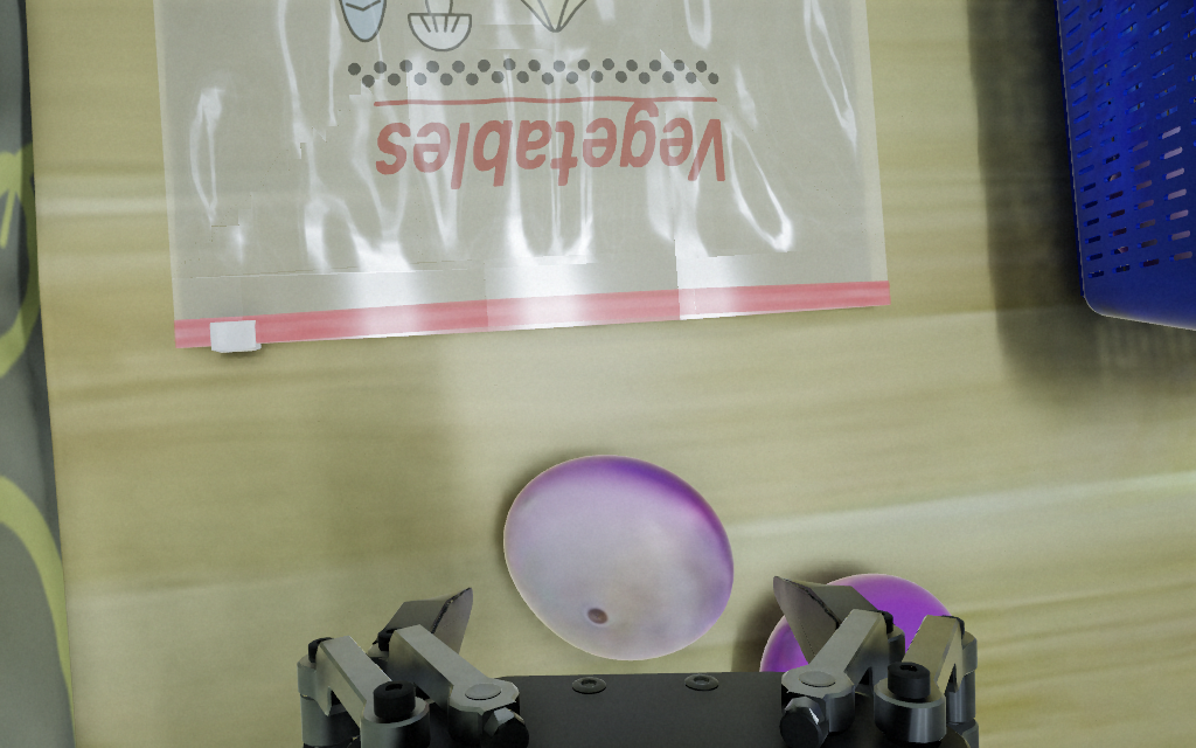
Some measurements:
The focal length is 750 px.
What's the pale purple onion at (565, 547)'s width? 7.8 cm.
